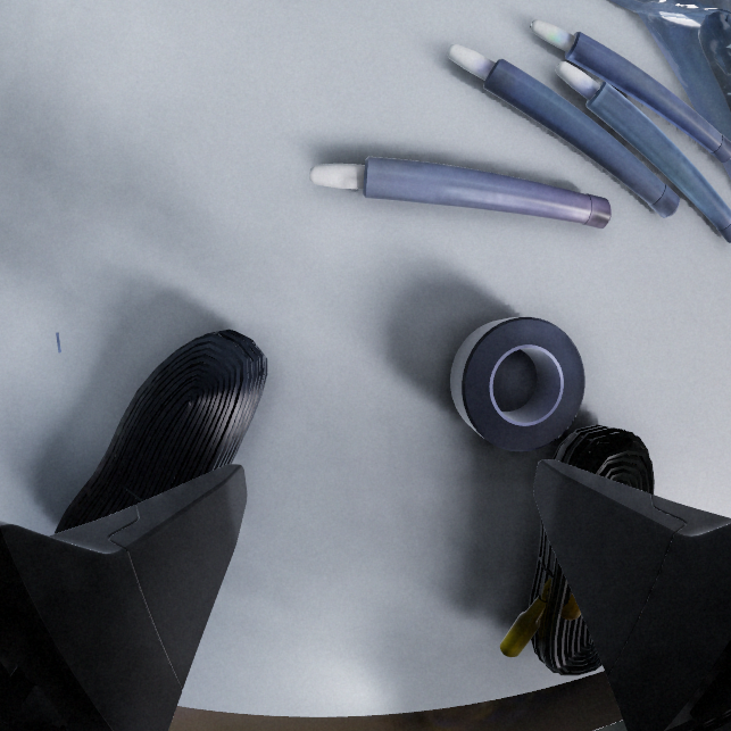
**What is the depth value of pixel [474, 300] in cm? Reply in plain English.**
Maybe 16.8 cm.

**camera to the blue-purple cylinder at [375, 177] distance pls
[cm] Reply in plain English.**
14.9 cm or so.

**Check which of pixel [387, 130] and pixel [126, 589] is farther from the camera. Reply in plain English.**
Pixel [387, 130].

